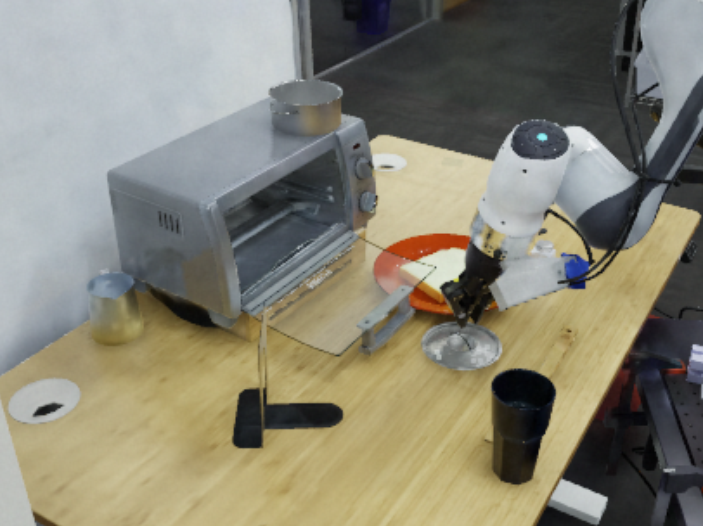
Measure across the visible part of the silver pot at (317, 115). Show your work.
True span ≈ 11.6 cm
Opposite edges: (268, 108), (341, 108)
Apparent span = 341 - 268 = 73 px
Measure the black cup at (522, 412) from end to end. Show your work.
True span ≈ 14.1 cm
Opposite edges: (522, 368), (522, 482)
Apparent span = 482 - 368 = 114 px
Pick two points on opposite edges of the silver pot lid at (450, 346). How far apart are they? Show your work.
True span ≈ 12.3 cm
Opposite edges: (421, 346), (501, 346)
Apparent span = 501 - 421 = 80 px
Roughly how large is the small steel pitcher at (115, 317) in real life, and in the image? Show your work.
True span ≈ 11.0 cm
Opposite edges: (112, 273), (118, 345)
Apparent span = √((118 - 112)² + (345 - 273)²) = 72 px
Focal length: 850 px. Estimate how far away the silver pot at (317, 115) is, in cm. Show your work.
Depth = focal length × true span / apparent span = 850 × 11.6 / 73 = 135.1 cm
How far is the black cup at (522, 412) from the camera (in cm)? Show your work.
Depth = focal length × true span / apparent span = 850 × 14.1 / 114 = 105.1 cm
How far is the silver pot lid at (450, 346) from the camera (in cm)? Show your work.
Depth = focal length × true span / apparent span = 850 × 12.3 / 80 = 130.7 cm
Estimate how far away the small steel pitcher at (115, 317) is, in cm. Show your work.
Depth = focal length × true span / apparent span = 850 × 11.0 / 72 = 129.9 cm
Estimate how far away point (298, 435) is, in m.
1.122
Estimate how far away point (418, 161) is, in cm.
189.5
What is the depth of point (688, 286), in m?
3.037
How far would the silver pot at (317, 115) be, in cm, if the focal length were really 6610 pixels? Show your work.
Depth = focal length × true span / apparent span = 6610 × 11.6 / 73 = 1050.4 cm
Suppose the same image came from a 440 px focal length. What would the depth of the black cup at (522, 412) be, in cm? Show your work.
Depth = focal length × true span / apparent span = 440 × 14.1 / 114 = 54.4 cm
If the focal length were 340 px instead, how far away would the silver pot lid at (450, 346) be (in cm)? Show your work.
Depth = focal length × true span / apparent span = 340 × 12.3 / 80 = 52.3 cm
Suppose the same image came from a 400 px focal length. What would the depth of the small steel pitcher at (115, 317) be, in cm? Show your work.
Depth = focal length × true span / apparent span = 400 × 11.0 / 72 = 61.1 cm
